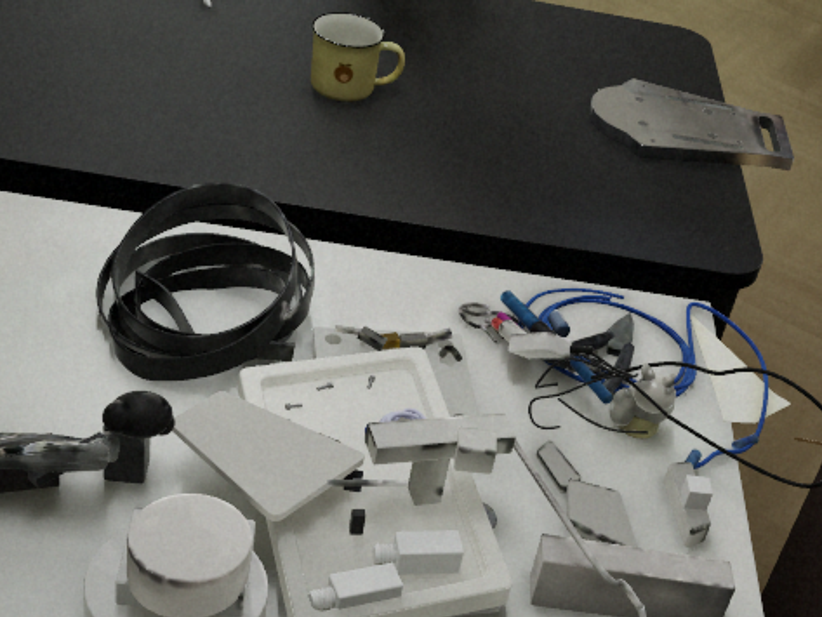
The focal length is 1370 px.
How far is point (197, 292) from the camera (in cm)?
152.0
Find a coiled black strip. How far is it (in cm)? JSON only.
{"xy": [259, 334], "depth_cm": 140.4}
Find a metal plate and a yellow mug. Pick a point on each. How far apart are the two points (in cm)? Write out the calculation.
Metal plate: at (689, 132), depth: about 191.7 cm
Yellow mug: at (339, 51), depth: about 178.9 cm
Offset in the image plane: about 47.9 cm
Depth offset = 191.7 - 178.9 = 12.8 cm
Straight-line distance = sqrt(offset in the image plane^2 + depth offset^2) = sqrt(47.9^2 + 12.8^2) = 49.6 cm
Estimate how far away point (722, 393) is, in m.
1.551
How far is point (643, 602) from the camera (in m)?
1.259
